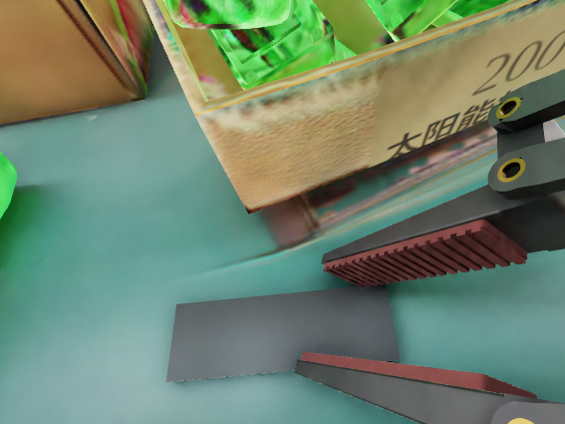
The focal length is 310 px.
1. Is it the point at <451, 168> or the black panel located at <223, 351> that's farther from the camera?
point at <451, 168>
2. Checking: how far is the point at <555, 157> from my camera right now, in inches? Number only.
2.2
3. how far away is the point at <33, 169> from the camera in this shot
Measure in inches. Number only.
8.2
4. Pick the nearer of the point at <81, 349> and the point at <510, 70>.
point at <510, 70>
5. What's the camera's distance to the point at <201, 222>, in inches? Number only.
6.6
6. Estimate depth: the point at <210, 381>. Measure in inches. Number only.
5.1
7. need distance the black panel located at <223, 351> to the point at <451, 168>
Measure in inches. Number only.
5.7
